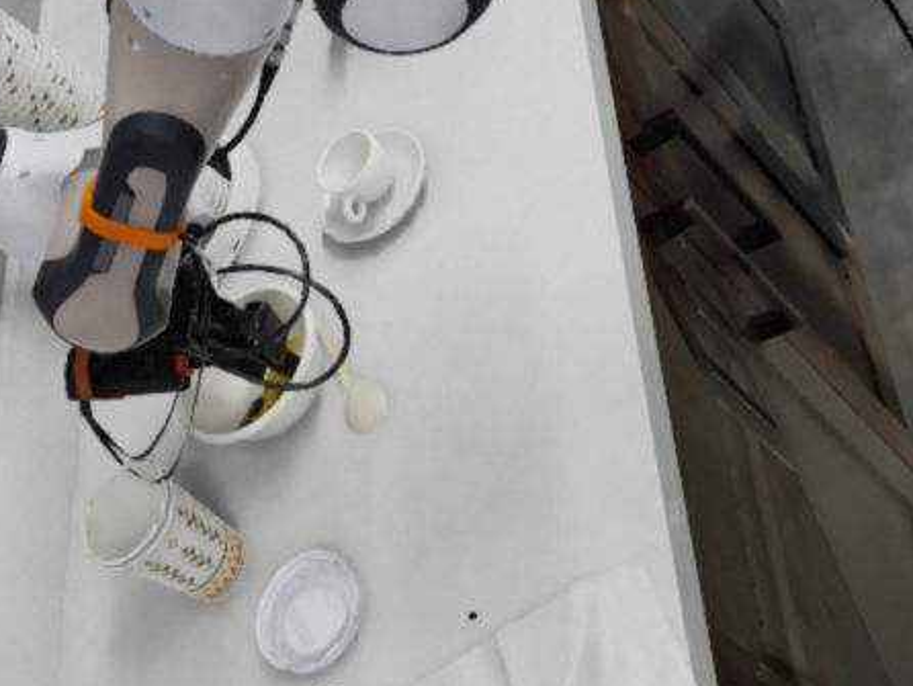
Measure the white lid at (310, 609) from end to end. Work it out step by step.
Real span ≈ 9.6 cm
Edges: (281, 669), (337, 557)
Span in the image = √((337 - 281)² + (669 - 557)²) = 125 px
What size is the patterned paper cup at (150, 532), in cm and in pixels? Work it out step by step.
Real span ≈ 13.9 cm
Edges: (98, 487), (224, 597)
Span in the image = √((224 - 98)² + (597 - 487)²) = 167 px
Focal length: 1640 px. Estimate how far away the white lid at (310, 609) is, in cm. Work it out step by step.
Depth = focal length · real span / span in the image = 1640 · 9.6 / 125 = 126.0 cm
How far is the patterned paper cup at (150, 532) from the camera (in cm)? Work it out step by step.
Depth = focal length · real span / span in the image = 1640 · 13.9 / 167 = 136.5 cm
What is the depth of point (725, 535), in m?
1.291
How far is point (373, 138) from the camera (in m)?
1.456
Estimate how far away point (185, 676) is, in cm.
134.8
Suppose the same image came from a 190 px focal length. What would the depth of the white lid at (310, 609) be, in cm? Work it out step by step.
Depth = focal length · real span / span in the image = 190 · 9.6 / 125 = 14.6 cm
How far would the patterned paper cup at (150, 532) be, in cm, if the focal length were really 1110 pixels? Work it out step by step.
Depth = focal length · real span / span in the image = 1110 · 13.9 / 167 = 92.4 cm
